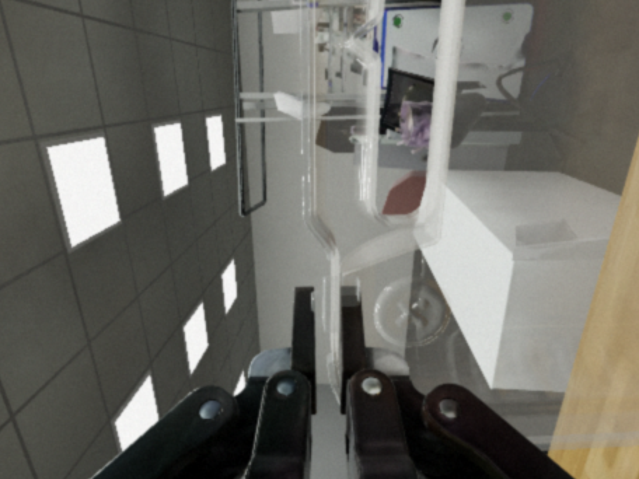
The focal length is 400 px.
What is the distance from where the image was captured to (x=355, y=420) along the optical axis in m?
0.092

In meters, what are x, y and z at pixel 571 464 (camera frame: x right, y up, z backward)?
(0.430, -0.393, -0.663)

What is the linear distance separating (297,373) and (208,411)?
0.024m

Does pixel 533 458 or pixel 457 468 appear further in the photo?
pixel 457 468

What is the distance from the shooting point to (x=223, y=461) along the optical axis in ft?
0.324

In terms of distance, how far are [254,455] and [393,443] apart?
0.031 meters

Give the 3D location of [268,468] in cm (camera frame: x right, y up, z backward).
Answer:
(-1.0, -4.7, -7.9)

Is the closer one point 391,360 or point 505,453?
point 505,453

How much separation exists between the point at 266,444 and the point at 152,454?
0.025m

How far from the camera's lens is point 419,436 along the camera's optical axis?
0.094 meters

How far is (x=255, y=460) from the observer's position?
82 mm

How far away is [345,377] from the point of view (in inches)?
4.31

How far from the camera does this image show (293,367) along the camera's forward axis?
0.358ft

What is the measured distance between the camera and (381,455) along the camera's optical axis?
8.4 centimetres

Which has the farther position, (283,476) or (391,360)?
(391,360)

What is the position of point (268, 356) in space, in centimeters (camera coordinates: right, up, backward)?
(-1.5, -3.6, -11.6)

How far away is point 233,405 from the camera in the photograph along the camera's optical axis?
96mm

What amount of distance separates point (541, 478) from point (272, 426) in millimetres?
58

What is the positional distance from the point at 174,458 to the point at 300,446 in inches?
1.08

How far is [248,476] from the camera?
0.077m

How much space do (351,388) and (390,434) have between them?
0.049 feet
